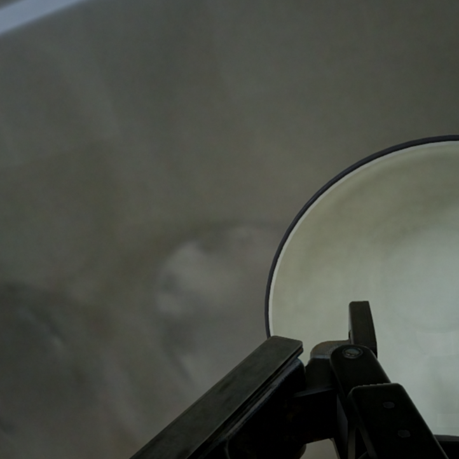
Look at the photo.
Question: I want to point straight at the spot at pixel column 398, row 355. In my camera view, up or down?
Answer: down

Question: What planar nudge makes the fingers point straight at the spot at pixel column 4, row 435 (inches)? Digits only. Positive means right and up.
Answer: (-11.7, -7.1)

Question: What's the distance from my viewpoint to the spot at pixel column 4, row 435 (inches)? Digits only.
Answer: 15.4

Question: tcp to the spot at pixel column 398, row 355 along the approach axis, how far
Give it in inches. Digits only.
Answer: 3.4

